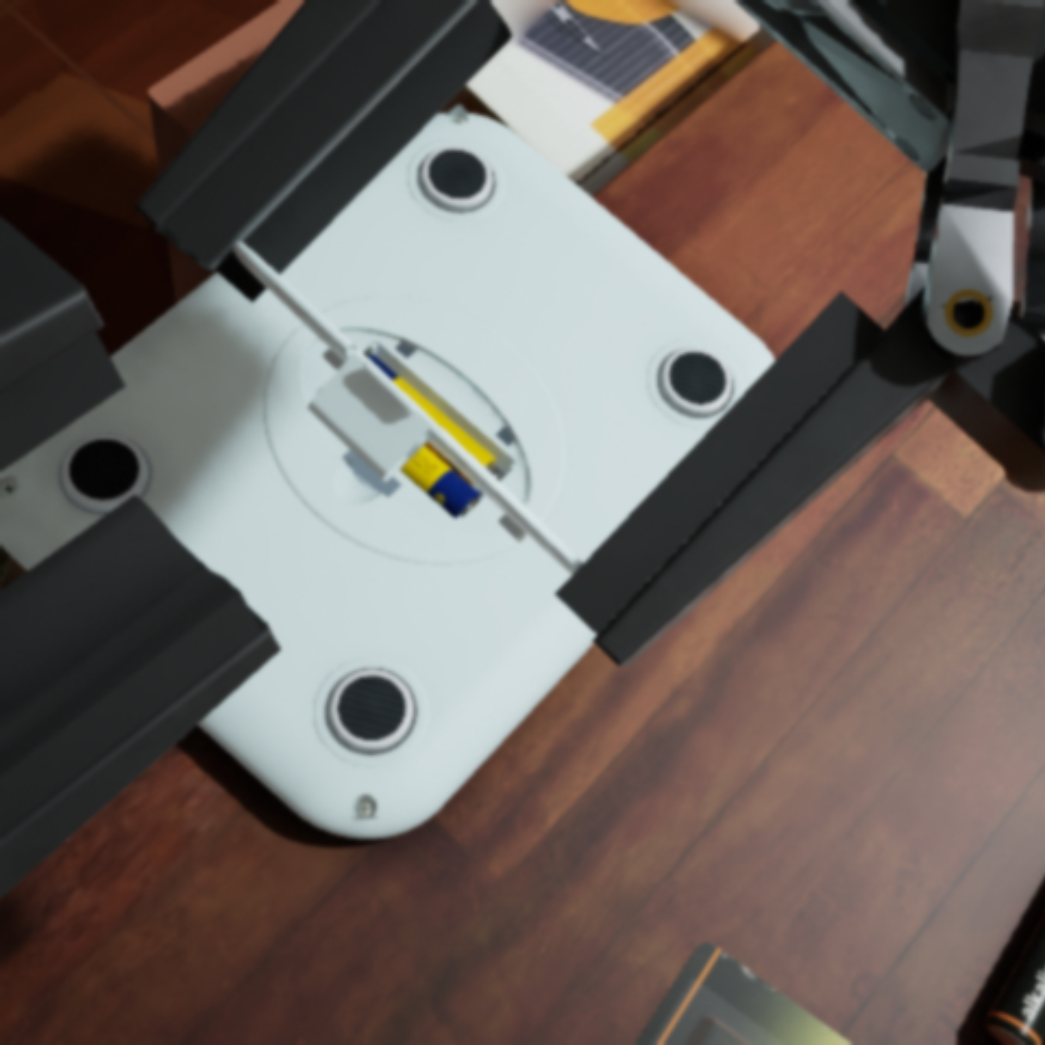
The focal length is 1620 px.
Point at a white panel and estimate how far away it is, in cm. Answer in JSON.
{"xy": [382, 447], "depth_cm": 19.7}
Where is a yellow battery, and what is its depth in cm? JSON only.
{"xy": [429, 480], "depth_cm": 40.6}
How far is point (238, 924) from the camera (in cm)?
37.0
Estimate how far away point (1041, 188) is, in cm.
23.2
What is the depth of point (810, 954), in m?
0.397
